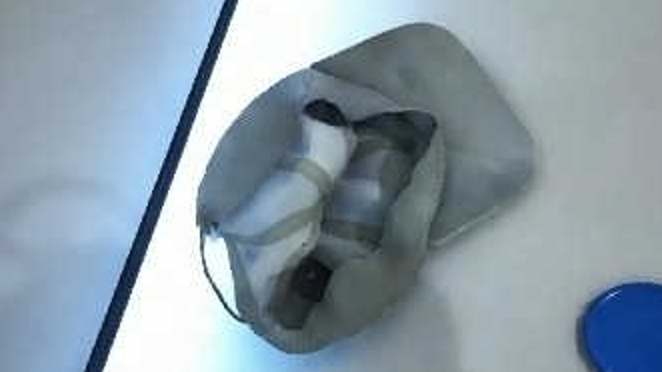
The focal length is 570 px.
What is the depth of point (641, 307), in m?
0.364
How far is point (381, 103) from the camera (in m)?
0.427
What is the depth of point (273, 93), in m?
0.431
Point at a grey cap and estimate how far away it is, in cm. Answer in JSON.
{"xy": [329, 233], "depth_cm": 42.6}
